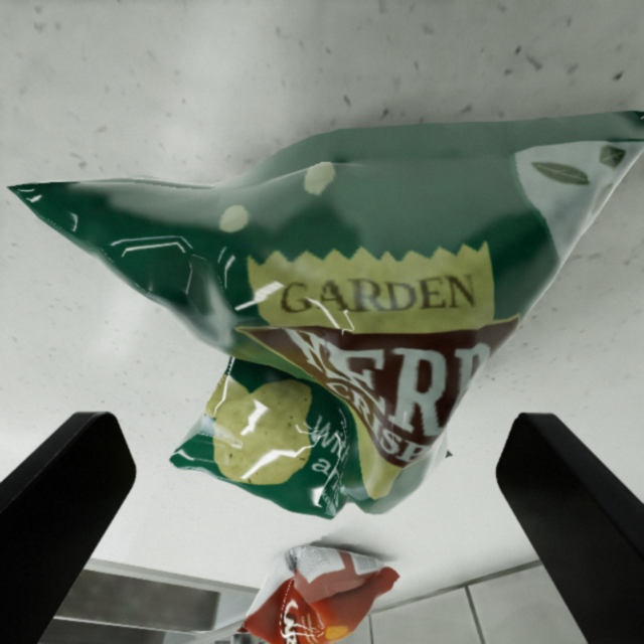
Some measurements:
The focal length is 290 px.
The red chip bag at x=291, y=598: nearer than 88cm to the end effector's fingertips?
Yep.
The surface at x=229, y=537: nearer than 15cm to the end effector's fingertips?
Nope.
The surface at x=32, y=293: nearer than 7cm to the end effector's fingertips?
Nope.
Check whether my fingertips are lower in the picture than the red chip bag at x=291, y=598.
Nope.
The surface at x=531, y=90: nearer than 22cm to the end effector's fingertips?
Yep.
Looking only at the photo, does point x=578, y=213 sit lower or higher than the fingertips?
Higher.
